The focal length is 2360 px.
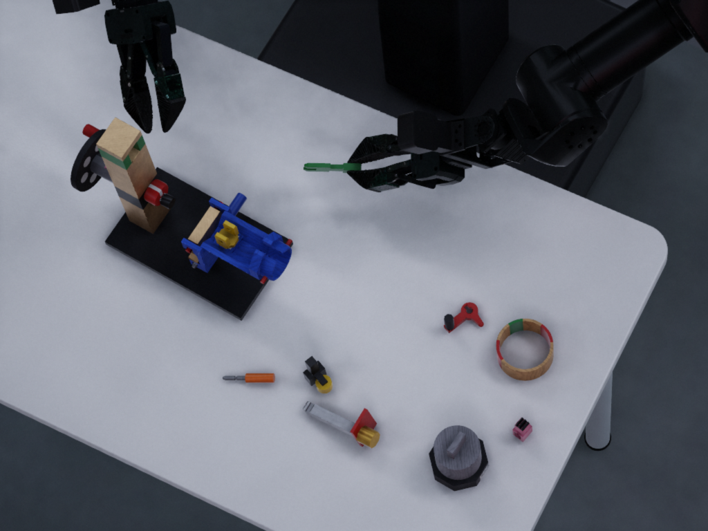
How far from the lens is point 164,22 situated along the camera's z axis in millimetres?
3129

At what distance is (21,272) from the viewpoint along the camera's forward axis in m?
3.24

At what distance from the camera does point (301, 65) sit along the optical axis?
399.1 cm

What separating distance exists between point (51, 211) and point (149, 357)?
26.2 cm

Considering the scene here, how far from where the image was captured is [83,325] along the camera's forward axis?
3199mm

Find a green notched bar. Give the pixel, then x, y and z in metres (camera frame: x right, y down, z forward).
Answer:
(339, 167), at (-0.020, -0.132, 3.180)

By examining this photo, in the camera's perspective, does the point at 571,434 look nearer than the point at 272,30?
Yes

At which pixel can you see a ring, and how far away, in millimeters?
(536, 324), 3110 millimeters

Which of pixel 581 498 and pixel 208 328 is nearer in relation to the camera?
pixel 208 328

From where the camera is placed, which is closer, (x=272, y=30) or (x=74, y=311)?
(x=74, y=311)

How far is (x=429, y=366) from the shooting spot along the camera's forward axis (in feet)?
10.28

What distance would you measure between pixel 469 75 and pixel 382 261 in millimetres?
737

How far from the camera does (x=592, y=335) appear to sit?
3.13 meters

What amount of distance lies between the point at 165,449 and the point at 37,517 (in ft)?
2.85

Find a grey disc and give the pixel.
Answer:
(467, 454)

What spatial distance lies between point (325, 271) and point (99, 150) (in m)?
0.37

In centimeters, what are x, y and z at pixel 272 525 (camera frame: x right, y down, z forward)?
(-10.5, 33.8, 306.8)

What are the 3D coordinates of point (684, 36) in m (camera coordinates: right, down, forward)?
(0.410, -0.284, 2.928)

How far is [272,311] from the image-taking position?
3184 millimetres

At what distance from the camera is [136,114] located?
10.410ft

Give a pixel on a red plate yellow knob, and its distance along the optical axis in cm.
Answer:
(361, 429), 306.9 cm

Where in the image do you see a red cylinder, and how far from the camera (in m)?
(153,187), 3.122 m
